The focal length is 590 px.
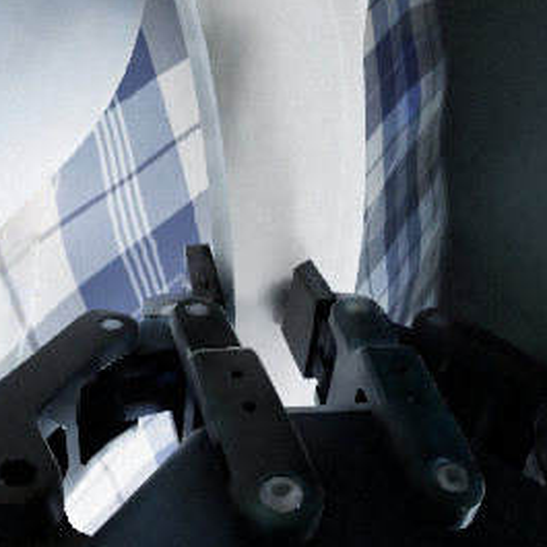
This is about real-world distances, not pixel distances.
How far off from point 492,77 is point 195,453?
1.451 meters

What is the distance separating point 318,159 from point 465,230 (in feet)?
5.211

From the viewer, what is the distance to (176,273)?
703 mm

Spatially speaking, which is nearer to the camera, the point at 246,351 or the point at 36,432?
the point at 36,432

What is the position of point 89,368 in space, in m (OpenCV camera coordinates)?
(-0.033, 0.017, 0.102)

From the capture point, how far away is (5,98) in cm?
32.0

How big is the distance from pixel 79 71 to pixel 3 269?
0.208m

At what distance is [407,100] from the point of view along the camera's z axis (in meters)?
1.082

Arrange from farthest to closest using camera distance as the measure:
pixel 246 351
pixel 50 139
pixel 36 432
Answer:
pixel 50 139 > pixel 246 351 > pixel 36 432

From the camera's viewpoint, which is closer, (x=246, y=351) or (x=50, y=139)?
(x=246, y=351)

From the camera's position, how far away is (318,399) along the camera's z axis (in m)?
0.138

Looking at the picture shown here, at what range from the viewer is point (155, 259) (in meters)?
0.668

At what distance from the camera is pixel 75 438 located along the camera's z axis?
101 mm

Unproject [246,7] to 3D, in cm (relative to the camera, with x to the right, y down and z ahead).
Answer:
(-0.3, -4.8, 9.9)

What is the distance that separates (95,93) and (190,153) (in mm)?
242

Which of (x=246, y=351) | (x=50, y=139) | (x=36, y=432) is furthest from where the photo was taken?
(x=50, y=139)

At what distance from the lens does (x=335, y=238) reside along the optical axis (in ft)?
0.602

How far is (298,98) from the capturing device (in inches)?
4.95

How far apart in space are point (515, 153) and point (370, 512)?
1.506m

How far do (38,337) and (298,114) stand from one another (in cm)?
49.9

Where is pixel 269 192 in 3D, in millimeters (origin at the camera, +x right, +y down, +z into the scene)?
(-1, -18, 130)

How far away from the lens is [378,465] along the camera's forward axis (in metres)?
0.090
